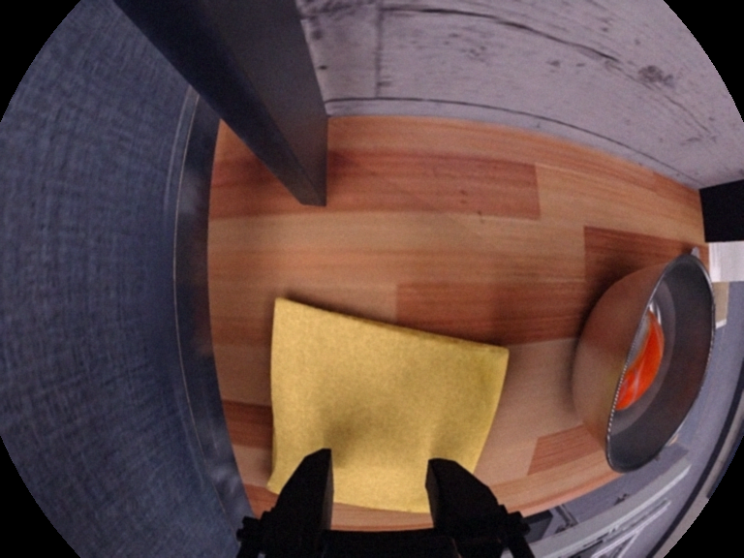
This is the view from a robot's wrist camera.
Input: vertical offset of the spot at (651, 232) from the tool axis in the end effector's frame (centimetres)?
Output: Up 11.7 cm.
Input: How much should the hand move up or down, in its own frame, to line up with the spot at (433, 123) (centimetres)?
Output: Up 15.9 cm.
Input: Is the spot at (549, 294) within a radius of 20 cm around the gripper fingertips? Yes or no?
Output: Yes.
Input: depth from camera for the spot at (651, 232)
In centimetres, please.
Output: 11.5 cm.
Input: Still short of the spot at (433, 123) after the jaws advance 3 cm straight ahead? Yes or no?
Output: No.
Input: How big is the sideways gap from the hand to the spot at (651, 232), and which way (centimetres)?
Output: Right 18.1 cm.
